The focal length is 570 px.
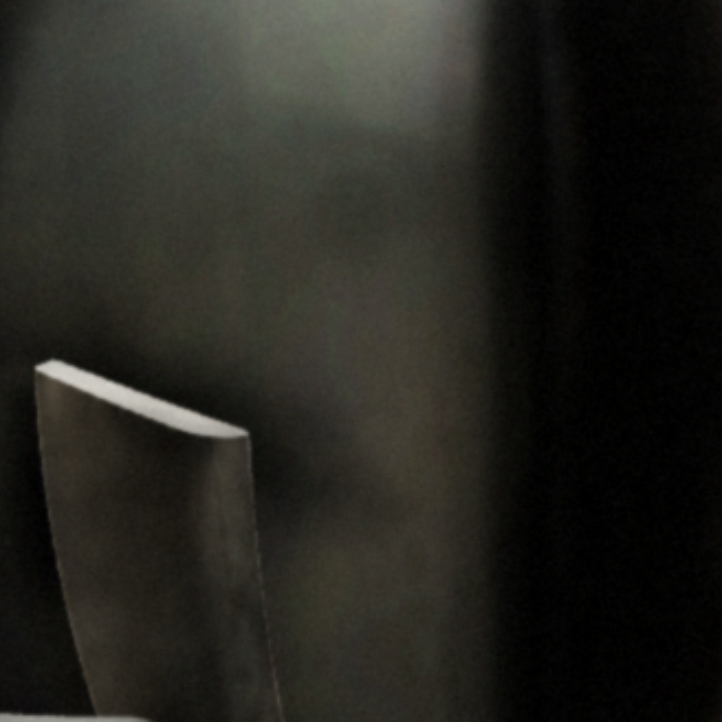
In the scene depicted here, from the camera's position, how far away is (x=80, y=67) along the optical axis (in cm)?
8.0

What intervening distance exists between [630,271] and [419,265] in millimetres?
43

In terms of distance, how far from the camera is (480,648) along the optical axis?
113mm

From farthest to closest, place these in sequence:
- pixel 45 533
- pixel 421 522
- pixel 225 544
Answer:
pixel 421 522 > pixel 45 533 > pixel 225 544

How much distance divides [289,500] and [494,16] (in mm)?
112

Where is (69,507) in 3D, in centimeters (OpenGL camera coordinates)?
(-3.9, -1.9, -6.8)

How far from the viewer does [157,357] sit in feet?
0.29

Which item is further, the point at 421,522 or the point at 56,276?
the point at 421,522

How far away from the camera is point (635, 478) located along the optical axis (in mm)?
104

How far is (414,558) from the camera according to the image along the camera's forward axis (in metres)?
0.11

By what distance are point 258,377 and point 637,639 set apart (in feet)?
0.31

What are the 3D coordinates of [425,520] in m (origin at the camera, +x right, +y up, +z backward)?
(0.012, -0.031, -0.107)

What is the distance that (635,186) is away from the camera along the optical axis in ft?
0.33

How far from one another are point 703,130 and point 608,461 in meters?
0.07

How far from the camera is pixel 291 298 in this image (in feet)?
0.32

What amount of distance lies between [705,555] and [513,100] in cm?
10.3

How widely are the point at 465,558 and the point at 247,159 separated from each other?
8.7cm

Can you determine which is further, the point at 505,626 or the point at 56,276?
the point at 505,626

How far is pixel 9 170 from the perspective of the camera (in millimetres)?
77

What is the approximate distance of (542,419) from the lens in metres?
0.12

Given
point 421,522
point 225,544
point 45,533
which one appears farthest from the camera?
point 421,522

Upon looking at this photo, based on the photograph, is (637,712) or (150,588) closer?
(150,588)

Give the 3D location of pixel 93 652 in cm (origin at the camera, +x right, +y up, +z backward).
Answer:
(-4.0, -4.1, -6.9)
